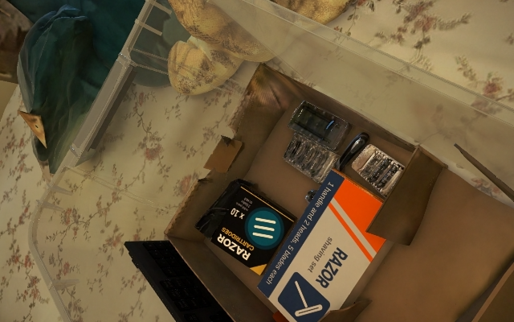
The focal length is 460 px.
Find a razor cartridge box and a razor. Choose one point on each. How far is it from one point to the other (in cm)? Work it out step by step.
Razor cartridge box: pixel (259, 218), depth: about 64.2 cm
Razor: pixel (348, 157), depth: about 59.8 cm
Offset across the image: about 14.4 cm
Depth offset = 64.2 - 59.8 = 4.4 cm
Straight-line distance = sqrt(offset across the image^2 + depth offset^2) = sqrt(14.4^2 + 4.4^2) = 15.1 cm
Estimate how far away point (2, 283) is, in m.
1.03
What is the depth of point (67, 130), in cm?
81.9
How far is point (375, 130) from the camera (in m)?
0.56
